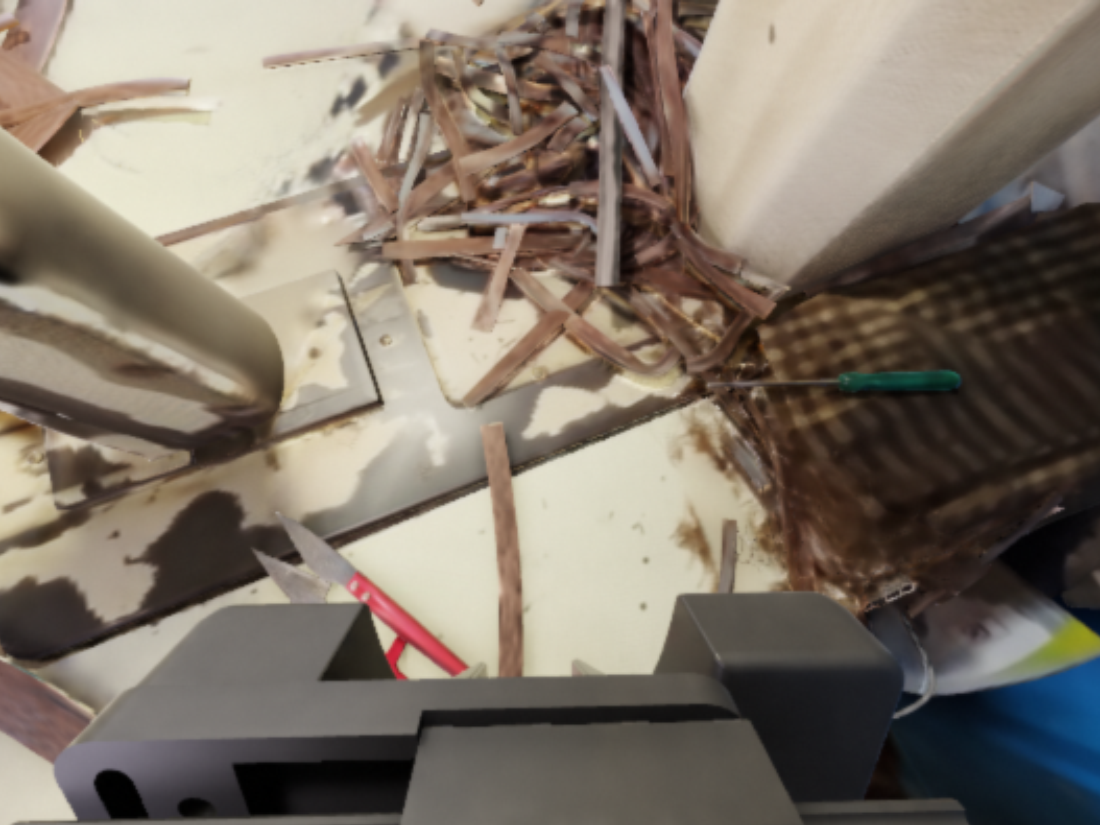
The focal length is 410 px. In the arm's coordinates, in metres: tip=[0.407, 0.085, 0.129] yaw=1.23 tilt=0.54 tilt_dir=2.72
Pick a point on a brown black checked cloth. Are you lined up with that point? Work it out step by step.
Brown black checked cloth: at (1038, 431)
Going straight down, the gripper lands at: (525, 639)
Error right in the picture ≈ 0.246 m
Error up in the picture ≈ 0.086 m
Picture right, in the arm's axes = (cos(yaw), sin(yaw)) = (cos(1.23), sin(1.23)) = (0.334, 0.942)
Picture up, in the arm's axes = (-sin(yaw), cos(yaw)) = (-0.942, 0.334)
Move = error right * picture right + error up * picture up = 0.246 * (0.334, 0.942) + 0.086 * (-0.942, 0.334) = (0.001, 0.260) m
Target = tip + move = (0.407, 0.085) + (0.001, 0.260) = (0.408, 0.345) m
Distance to move = sqrt(0.001^2 + 0.260^2) = 0.260 m
Lined up (within 0.02 m)? 0.260 >= 0.02, so no
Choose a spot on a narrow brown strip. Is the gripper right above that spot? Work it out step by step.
Narrow brown strip: at (501, 462)
Going straight down, the gripper lands at: (525, 639)
Error right in the picture ≈ -0.009 m
Error up in the picture ≈ 0.077 m
Picture right, in the arm's axes = (cos(yaw), sin(yaw)) = (cos(1.23), sin(1.23)) = (0.334, 0.942)
Picture up, in the arm's axes = (-sin(yaw), cos(yaw)) = (-0.942, 0.334)
Move = error right * picture right + error up * picture up = -0.009 * (0.334, 0.942) + 0.077 * (-0.942, 0.334) = (-0.076, 0.017) m
Target = tip + move = (0.407, 0.085) + (-0.076, 0.017) = (0.331, 0.102) m
Distance to move = sqrt((-0.076)^2 + 0.017^2) = 0.078 m
Lined up (within 0.02 m)? 0.078 >= 0.02, so no
